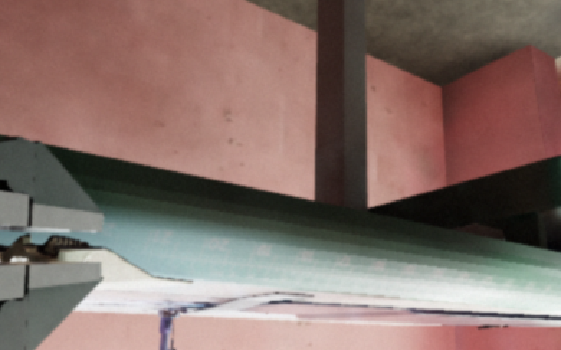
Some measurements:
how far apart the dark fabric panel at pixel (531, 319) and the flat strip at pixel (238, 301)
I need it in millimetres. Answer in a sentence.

The actual distance between the dark fabric panel at pixel (531, 319) and the flat strip at pixel (238, 301) is close to 271 millimetres.

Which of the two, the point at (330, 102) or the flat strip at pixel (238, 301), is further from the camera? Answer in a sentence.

Comparing the point at (330, 102) with the flat strip at pixel (238, 301), the object at greater depth is the point at (330, 102).

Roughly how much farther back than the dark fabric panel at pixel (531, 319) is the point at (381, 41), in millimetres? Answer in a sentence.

The depth of the point at (381, 41) exceeds that of the dark fabric panel at pixel (531, 319) by 916 millimetres.

